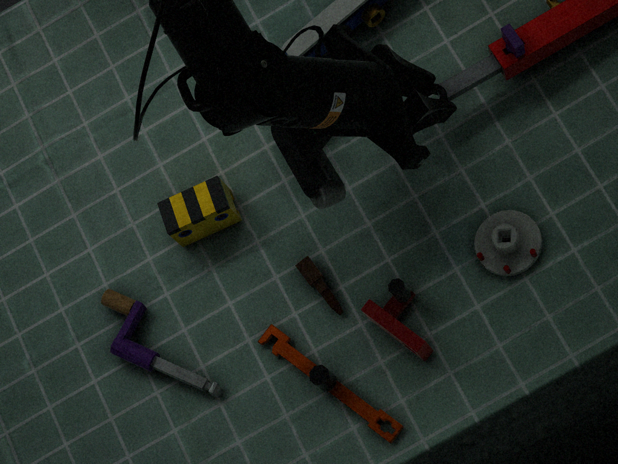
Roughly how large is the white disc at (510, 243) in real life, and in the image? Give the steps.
True span ≈ 5.8 cm
Edge pixels: (474, 243), (541, 243)
Span in pixels = 541 - 474 = 67 px
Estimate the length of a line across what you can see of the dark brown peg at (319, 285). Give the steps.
True span ≈ 5.9 cm
Edge pixels: (301, 260), (341, 314)
Span in pixels = √((341 - 301)² + (314 - 260)²) = 67 px
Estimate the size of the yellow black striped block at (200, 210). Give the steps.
True span ≈ 6.9 cm
Edge pixels: (165, 227), (233, 196)
Span in pixels = √((233 - 165)² + (227 - 196)²) = 75 px
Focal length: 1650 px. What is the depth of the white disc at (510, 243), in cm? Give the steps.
Depth = focal length · true span / span in pixels = 1650 · 5.8 / 67 = 142.8 cm
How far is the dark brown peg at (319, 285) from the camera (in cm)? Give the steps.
Depth = focal length · true span / span in pixels = 1650 · 5.9 / 67 = 145.3 cm
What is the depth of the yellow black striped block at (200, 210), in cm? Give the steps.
Depth = focal length · true span / span in pixels = 1650 · 6.9 / 75 = 151.8 cm
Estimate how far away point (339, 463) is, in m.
1.394
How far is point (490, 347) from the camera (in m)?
1.388
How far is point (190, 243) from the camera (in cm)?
149.8
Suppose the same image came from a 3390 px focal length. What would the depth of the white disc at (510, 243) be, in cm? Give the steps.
Depth = focal length · true span / span in pixels = 3390 · 5.8 / 67 = 293.5 cm
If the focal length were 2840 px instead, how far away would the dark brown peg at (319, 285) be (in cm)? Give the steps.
Depth = focal length · true span / span in pixels = 2840 · 5.9 / 67 = 250.1 cm
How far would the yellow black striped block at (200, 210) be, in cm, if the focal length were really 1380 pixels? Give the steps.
Depth = focal length · true span / span in pixels = 1380 · 6.9 / 75 = 127.0 cm
